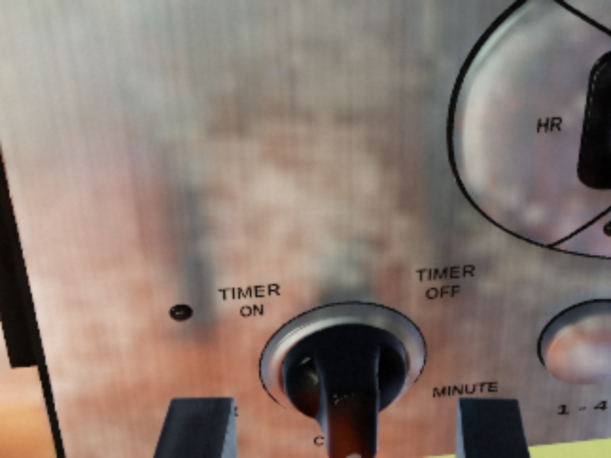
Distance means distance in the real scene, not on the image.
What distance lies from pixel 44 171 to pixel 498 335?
0.06 metres

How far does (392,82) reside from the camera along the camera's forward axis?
133 mm

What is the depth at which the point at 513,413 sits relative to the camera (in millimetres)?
144

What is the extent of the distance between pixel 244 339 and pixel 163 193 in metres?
0.02

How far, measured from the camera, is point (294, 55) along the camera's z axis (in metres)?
0.13

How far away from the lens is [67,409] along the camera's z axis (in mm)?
160

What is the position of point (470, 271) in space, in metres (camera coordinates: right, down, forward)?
(0.019, 0.005, 0.151)

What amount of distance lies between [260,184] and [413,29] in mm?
24

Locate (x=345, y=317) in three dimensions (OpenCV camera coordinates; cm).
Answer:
(0.5, 1.0, 15.2)

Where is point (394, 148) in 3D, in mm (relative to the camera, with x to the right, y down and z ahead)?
(9, -8, 139)

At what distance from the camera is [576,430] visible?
0.564 feet

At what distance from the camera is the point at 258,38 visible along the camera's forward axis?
0.13 meters

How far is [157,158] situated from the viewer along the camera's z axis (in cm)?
13.7

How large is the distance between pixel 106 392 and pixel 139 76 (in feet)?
0.15

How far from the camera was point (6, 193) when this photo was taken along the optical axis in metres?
0.14

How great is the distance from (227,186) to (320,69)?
0.057 feet

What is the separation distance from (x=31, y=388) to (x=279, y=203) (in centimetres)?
7.0

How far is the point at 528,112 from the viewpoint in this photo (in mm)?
135
